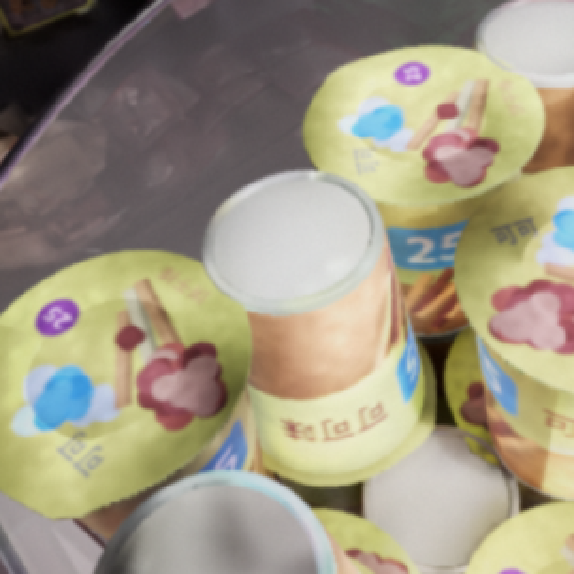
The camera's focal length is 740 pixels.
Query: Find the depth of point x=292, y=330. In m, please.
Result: Its depth is about 0.185m.
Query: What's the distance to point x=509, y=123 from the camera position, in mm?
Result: About 206mm from the camera.
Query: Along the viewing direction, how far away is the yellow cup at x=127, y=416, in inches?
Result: I'd say 6.7in.
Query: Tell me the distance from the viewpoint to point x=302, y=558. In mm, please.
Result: Estimated at 142mm.
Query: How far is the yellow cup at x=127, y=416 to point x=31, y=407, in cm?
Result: The distance is about 2.4cm.
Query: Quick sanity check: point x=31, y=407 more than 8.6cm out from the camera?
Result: yes
